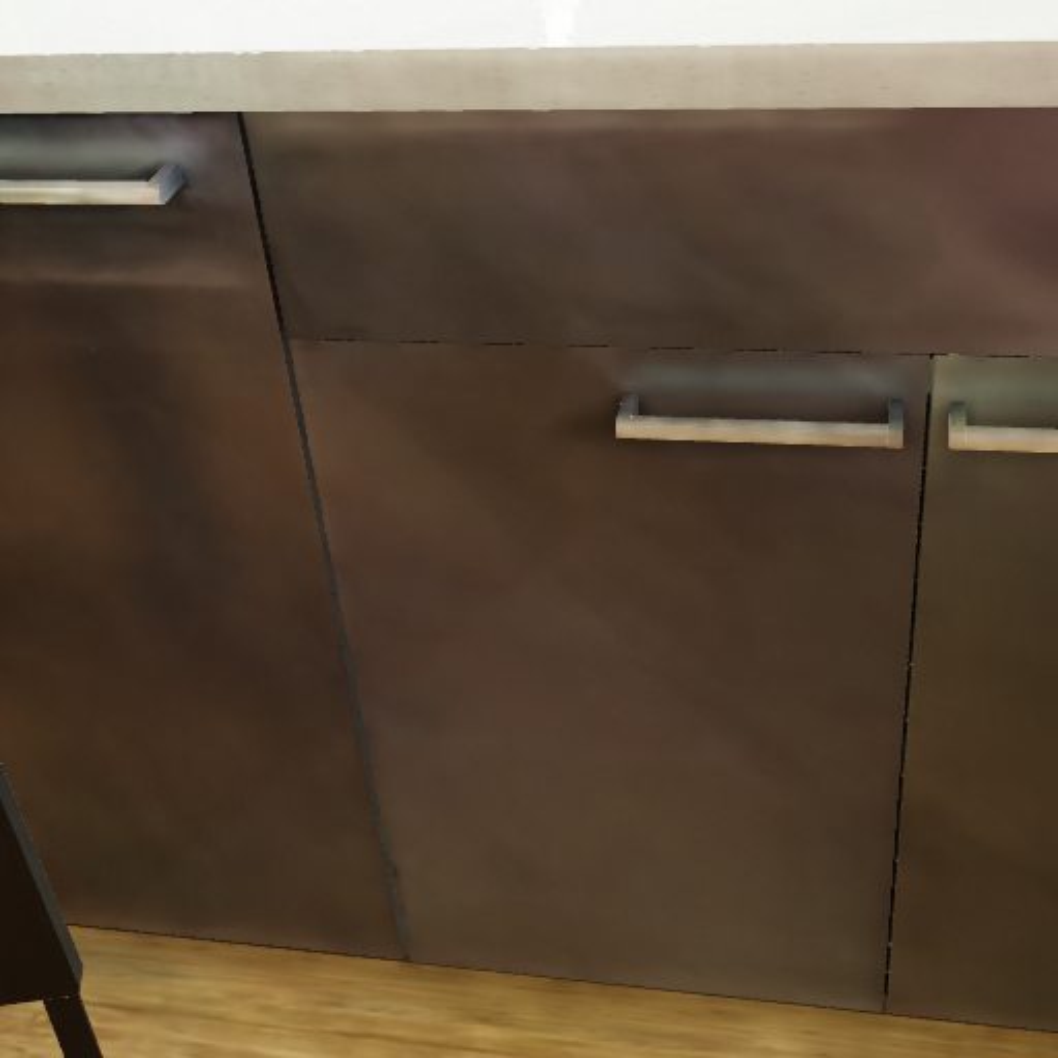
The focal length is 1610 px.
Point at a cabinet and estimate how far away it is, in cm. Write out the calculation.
Pixel: (668, 575)
Edges: (351, 666), (906, 683)
Apparent size = √((906 - 351)² + (683 - 666)²) = 555 px
Physical size ≈ 39.9 cm
Depth = focal length · physical size / apparent size = 1610 · 39.9 / 555 = 115.7 cm
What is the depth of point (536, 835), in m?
1.263
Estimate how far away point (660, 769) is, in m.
1.194
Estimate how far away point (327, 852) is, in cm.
132.4
